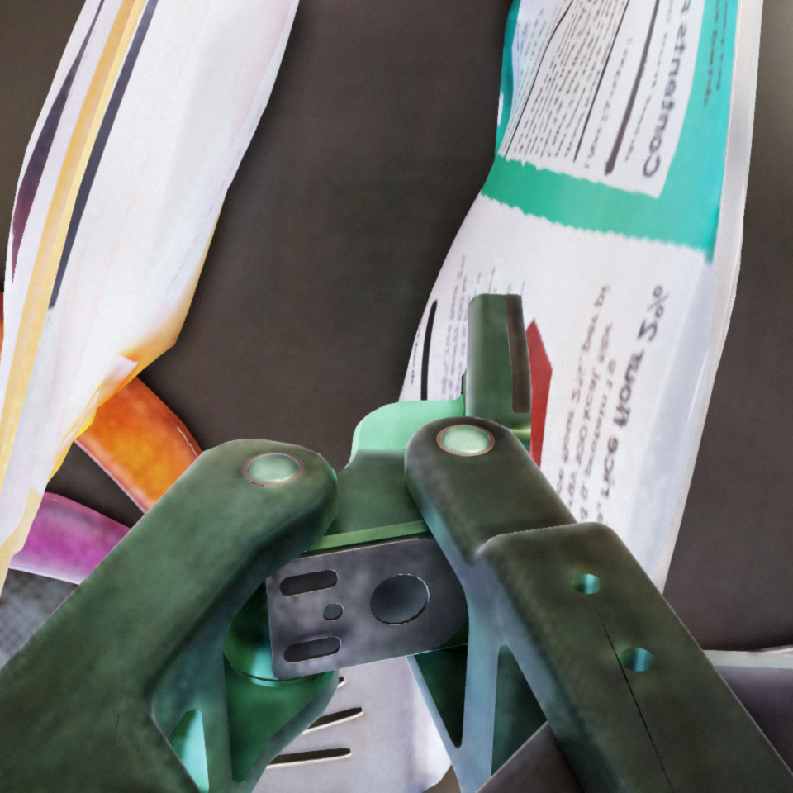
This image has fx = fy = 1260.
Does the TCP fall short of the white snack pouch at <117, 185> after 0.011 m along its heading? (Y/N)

Y.

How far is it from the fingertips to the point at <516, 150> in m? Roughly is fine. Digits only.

0.11

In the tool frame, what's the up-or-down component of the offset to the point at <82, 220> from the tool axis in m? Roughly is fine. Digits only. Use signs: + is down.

-0.02

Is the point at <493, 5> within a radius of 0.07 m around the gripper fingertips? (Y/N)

N.

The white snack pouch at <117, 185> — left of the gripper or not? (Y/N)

Y.

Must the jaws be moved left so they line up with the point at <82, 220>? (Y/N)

Y.

